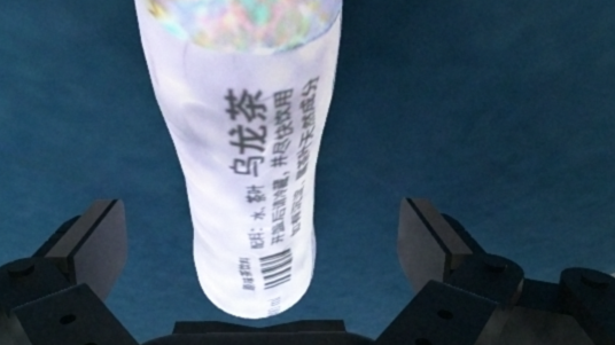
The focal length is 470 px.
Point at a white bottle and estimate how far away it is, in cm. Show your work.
Pixel: (234, 116)
Opposite edges: (155, 92), (332, 90)
Span in pixels = sqrt((332 - 155)**2 + (92 - 90)**2) = 177 px
True span ~ 5.6 cm
Distance from the camera = focal length * true span / span in pixels = 470 * 5.6 / 177 = 14.9 cm
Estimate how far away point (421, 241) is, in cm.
12.5
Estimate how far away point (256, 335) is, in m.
0.081
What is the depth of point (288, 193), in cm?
17.6
